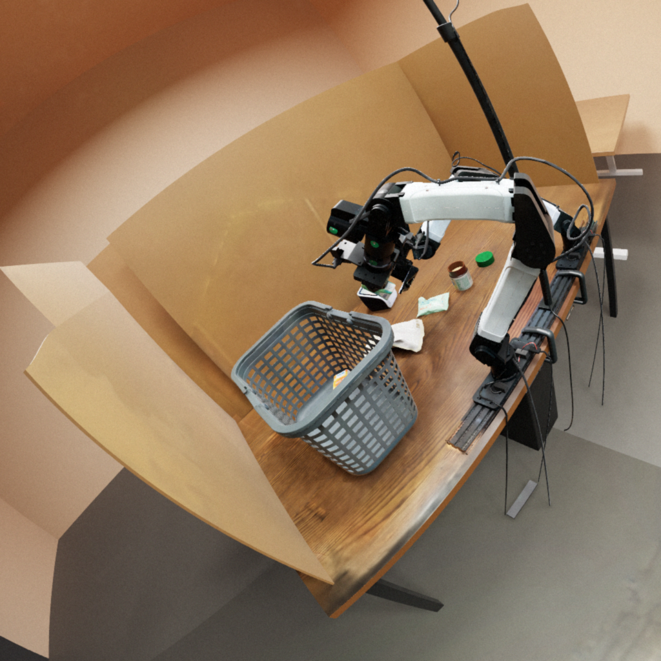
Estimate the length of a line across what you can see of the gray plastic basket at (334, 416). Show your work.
True size ≈ 27.5 cm
Edge pixels: (284, 437), (392, 328)
Size in pixels = sqrt((392 - 284)^2 + (437 - 328)^2) = 153 px
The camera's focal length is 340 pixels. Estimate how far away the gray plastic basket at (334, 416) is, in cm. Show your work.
Depth = focal length * true size / size in pixels = 340 * 27.5 / 153 = 61.1 cm
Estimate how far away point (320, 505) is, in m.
0.74
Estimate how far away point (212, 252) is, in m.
1.06
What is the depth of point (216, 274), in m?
1.08
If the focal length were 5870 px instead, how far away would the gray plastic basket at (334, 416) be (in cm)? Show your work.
Depth = focal length * true size / size in pixels = 5870 * 27.5 / 153 = 1055.1 cm
